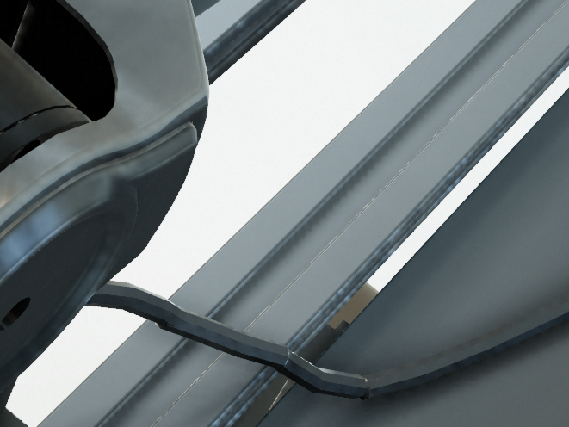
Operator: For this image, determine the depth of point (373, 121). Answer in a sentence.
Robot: Its depth is about 63.1 centimeters.
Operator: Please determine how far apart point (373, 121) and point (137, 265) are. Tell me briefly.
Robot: Close to 90.7 centimeters.
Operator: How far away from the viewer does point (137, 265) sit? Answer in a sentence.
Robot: It's about 152.8 centimeters away.
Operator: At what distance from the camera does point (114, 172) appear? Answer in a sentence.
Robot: That's 34.4 centimeters.
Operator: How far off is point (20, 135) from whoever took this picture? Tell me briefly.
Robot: Close to 33.4 centimeters.
